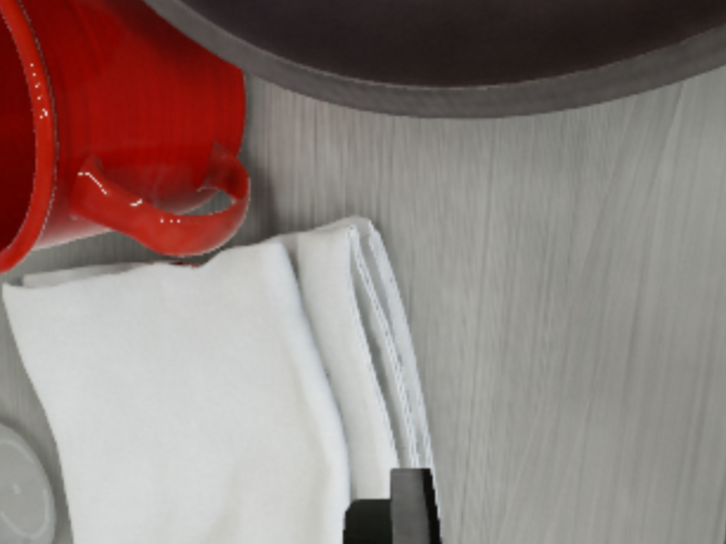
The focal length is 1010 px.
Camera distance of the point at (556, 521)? 27.9 centimeters
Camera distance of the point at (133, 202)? 27.0 centimeters
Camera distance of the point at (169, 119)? 28.8 centimeters
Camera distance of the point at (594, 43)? 20.6 centimeters
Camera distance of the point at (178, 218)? 27.0 centimeters
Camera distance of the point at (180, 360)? 33.2 centimeters
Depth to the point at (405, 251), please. 29.2 centimeters
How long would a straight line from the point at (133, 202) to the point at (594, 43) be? 12.8 centimeters
